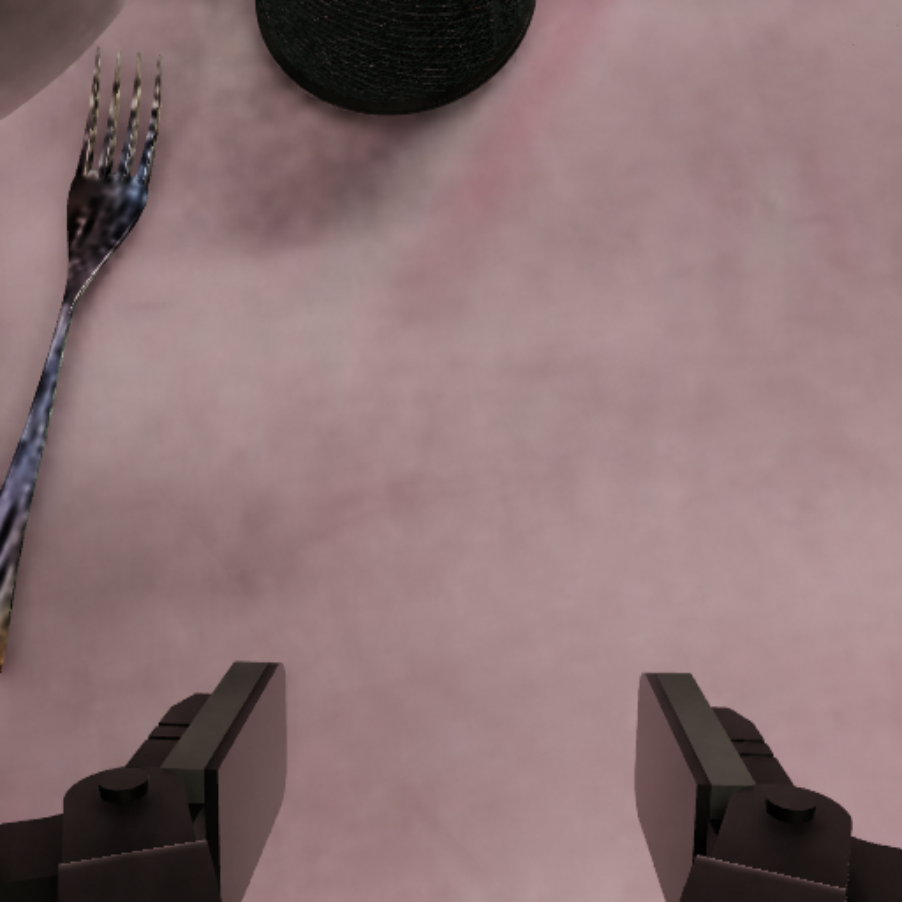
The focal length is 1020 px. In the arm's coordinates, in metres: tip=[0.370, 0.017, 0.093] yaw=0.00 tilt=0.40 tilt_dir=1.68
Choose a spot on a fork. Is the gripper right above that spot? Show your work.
Fork: at (99, 228)
Going straight down, the gripper lands at: (486, 724)
Offset right in the picture ≈ -0.113 m
Offset up in the picture ≈ 0.136 m
Picture right, in the arm's axes = (cos(yaw), sin(yaw)) = (cos(0.00), sin(0.00)) = (1.000, 0.000)
Picture up, in the arm's axes = (-sin(yaw), cos(yaw)) = (0.000, 1.000)
Move = offset right × picture right + offset up × picture up = -0.113 × (1.000, 0.000) + 0.136 × (0.000, 1.000) = (-0.113, 0.136) m
Target = tip + move = (0.370, 0.017) + (-0.113, 0.136) = (0.257, 0.153) m
Length of the move = √((-0.113)² + 0.136²) = 0.177 m
Lined up (within 0.02 m)? 0.177 ≥ 0.02, so no
